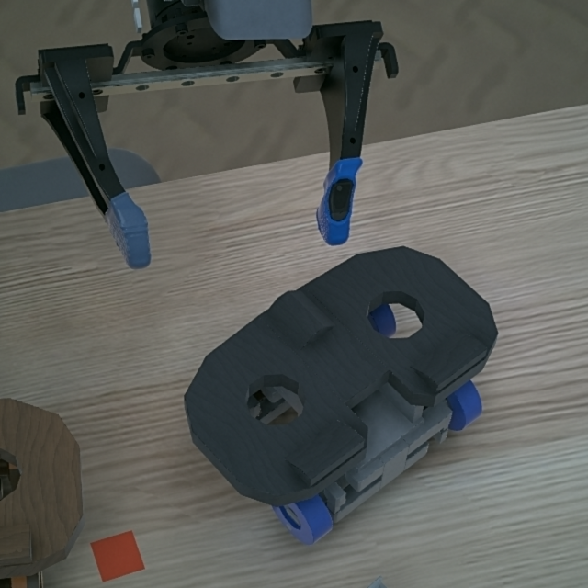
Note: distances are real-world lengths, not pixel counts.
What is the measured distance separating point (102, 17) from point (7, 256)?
1.19 metres

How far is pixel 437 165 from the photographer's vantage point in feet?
2.66

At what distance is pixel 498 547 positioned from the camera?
685mm

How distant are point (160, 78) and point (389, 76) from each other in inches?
4.08

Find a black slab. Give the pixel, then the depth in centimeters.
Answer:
(335, 394), 65.1 centimeters

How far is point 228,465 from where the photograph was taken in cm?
63.0

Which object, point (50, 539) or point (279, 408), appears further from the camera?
point (279, 408)

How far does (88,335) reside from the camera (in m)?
0.74

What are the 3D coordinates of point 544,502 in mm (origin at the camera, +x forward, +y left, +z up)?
(699, -115, -96)

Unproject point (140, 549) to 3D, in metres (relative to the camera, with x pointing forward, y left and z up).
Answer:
(0.677, 0.068, -0.114)

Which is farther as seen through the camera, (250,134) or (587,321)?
(250,134)

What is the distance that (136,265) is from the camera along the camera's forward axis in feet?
2.08

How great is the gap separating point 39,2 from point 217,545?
53.53 inches

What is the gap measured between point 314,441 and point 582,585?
0.469 feet

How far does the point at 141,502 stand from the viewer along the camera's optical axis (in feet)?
2.27

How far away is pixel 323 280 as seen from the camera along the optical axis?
2.249 ft

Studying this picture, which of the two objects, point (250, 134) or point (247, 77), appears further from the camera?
point (250, 134)

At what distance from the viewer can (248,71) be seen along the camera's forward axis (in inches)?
26.22
